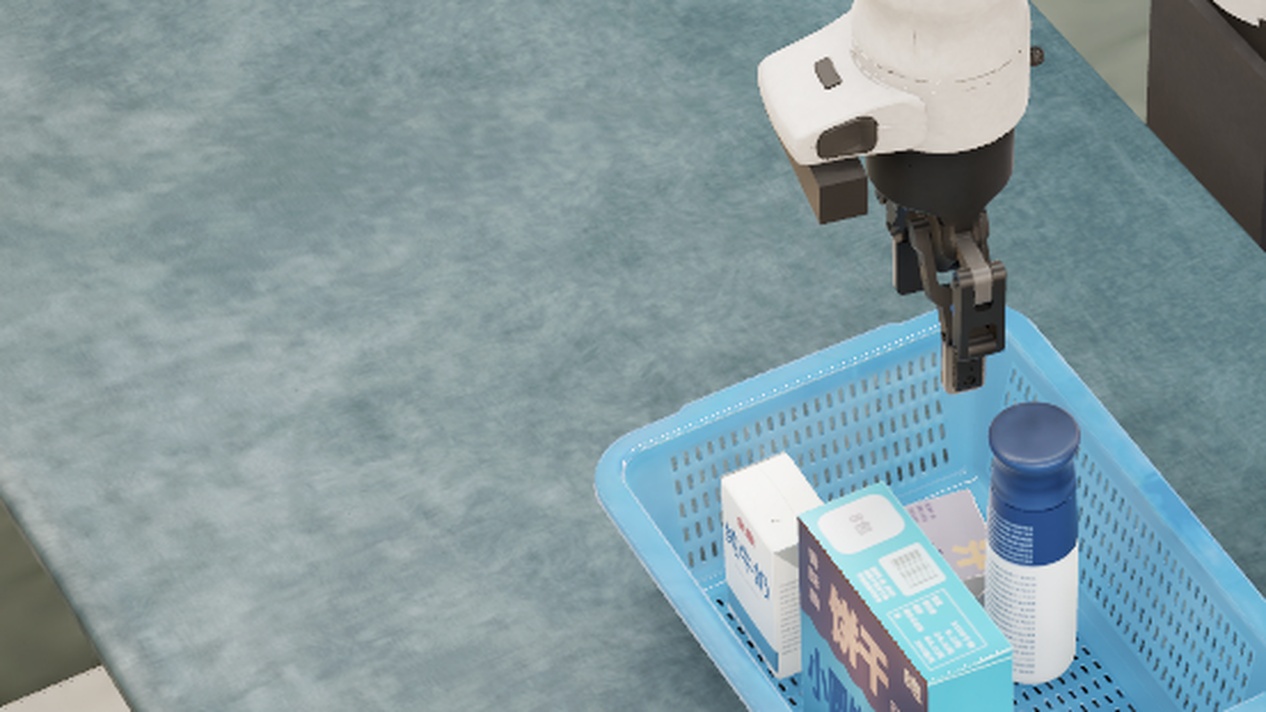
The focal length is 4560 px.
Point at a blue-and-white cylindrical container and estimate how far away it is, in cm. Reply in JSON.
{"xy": [1024, 562], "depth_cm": 242.0}
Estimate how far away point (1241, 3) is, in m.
2.85
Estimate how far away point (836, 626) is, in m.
2.37
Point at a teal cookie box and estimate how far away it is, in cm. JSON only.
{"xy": [889, 708], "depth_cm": 234.8}
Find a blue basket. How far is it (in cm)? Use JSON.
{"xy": [635, 475], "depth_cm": 248.7}
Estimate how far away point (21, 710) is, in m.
3.41
